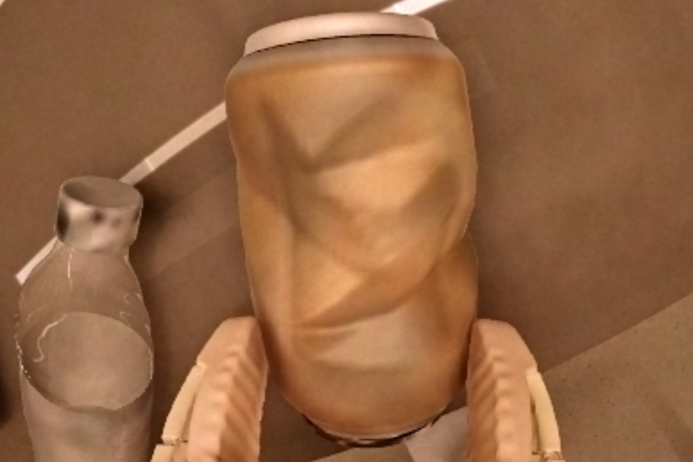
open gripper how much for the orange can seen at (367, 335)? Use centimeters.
6.2 centimeters
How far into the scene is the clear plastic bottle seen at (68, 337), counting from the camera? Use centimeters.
11.3 centimeters
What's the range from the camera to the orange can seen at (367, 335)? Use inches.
4.3 inches
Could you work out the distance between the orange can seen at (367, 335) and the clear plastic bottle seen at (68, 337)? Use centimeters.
10.0 centimeters
